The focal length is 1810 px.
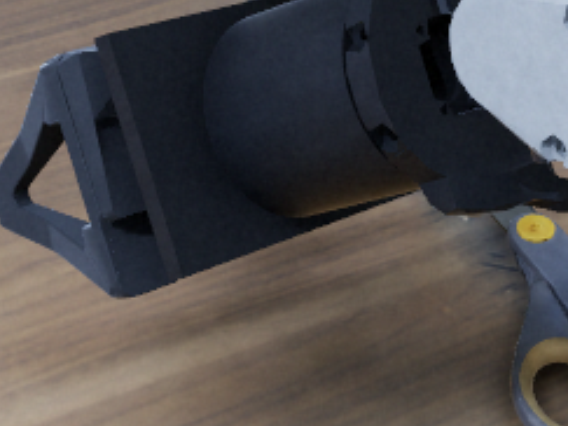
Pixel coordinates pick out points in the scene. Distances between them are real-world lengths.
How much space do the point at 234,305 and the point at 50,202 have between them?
0.09 m

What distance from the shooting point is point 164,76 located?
474 millimetres

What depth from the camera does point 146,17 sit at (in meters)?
0.79

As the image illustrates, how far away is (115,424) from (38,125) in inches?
6.01

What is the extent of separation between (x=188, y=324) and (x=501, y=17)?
11.95 inches

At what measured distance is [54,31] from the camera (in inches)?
30.70

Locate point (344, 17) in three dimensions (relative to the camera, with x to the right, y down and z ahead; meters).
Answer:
(0.015, -0.048, 0.446)

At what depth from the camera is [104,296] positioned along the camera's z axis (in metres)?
0.67

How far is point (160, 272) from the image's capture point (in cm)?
50.0

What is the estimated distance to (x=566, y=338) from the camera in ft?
2.14

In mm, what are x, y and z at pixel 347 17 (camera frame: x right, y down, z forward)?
(15, -47, 441)

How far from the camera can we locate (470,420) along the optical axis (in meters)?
0.64

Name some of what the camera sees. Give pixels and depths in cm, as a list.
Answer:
- scissors (545, 253): 68.6 cm

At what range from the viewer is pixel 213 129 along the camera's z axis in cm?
47.9
